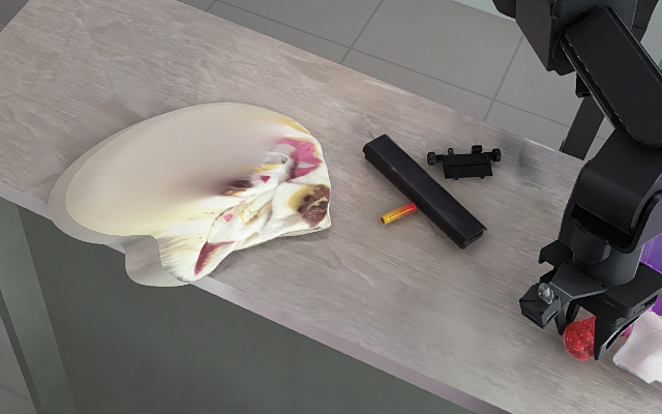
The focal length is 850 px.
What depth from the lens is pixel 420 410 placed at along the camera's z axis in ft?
3.613

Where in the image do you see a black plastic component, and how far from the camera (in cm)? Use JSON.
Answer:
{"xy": [465, 167], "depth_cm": 99.8}

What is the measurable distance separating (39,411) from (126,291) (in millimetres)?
475

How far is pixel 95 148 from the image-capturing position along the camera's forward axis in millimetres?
961

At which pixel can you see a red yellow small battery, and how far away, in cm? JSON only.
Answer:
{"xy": [383, 217], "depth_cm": 93.3}

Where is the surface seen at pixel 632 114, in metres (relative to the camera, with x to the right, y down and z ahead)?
(0.254, -0.078, 0.718)

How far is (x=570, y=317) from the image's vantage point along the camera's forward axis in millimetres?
848

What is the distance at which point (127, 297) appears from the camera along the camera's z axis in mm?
1242

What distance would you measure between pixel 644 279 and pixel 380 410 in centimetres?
48.3

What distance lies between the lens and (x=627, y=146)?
72.2 cm

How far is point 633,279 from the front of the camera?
769 millimetres

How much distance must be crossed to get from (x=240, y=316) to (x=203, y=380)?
0.241 meters

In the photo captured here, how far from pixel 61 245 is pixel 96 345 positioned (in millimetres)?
260

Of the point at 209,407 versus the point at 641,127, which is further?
the point at 209,407

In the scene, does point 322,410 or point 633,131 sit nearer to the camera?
point 633,131

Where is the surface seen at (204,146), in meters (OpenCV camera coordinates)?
(-0.141, -0.067, 0.949)

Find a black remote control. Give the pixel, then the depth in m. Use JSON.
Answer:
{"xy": [384, 173], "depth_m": 0.978}

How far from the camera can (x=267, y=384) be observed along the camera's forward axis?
124.1 cm

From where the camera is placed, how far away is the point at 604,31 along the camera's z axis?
76.1 cm

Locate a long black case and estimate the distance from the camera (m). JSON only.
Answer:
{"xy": [446, 211], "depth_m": 0.934}

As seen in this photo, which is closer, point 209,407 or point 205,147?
point 205,147
